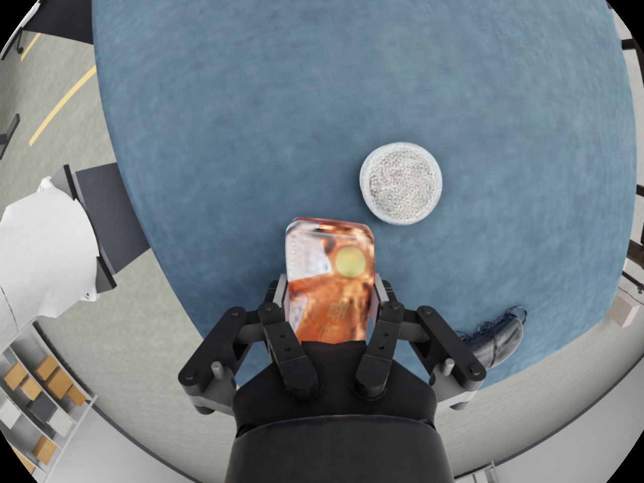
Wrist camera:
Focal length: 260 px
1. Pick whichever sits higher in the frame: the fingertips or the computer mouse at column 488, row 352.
The fingertips.
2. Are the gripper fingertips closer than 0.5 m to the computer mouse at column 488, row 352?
Yes.
